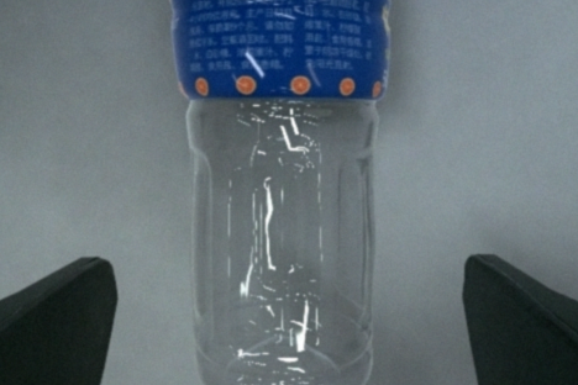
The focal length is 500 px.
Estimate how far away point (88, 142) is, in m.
0.192
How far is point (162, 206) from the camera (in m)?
0.199
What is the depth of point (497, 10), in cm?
17.9
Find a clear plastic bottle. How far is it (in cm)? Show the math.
Pixel: (301, 288)
Opposite edges: (190, 189), (373, 189)
Size in pixels = 373 - 190 = 183 px
True size ≈ 5.7 cm
Distance = focal length · true size / size in pixels = 500 · 5.7 / 183 = 15.6 cm
